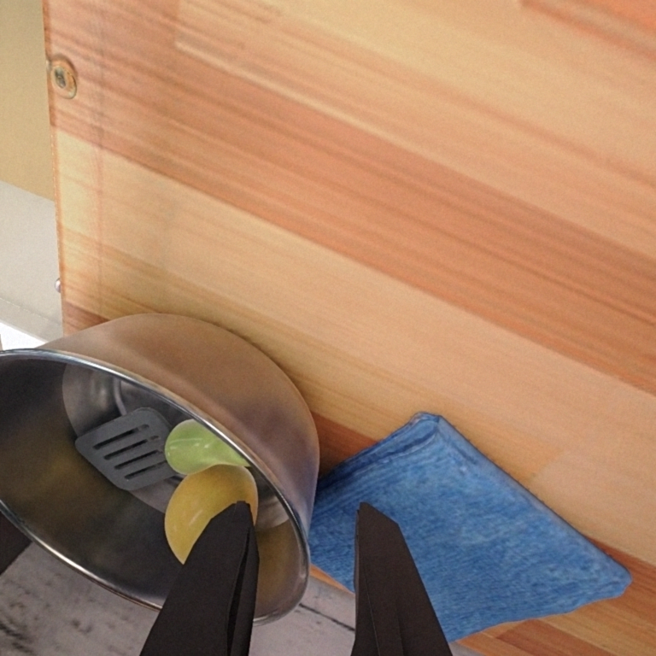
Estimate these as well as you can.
The spot at (290, 574) is at a depth of 0.12 meters.
The camera's distance to the spot at (239, 564) comes out to 0.09 meters.
The distance of the spot at (653, 600) from the spot at (76, 438) is about 0.23 meters.
From the viewpoint of this photo, the spot at (67, 538) is 0.14 meters away.
Along the camera's viewing axis, the spot at (653, 600) is 0.14 meters out.
The spot at (279, 12) has a depth from the camera of 0.08 meters.
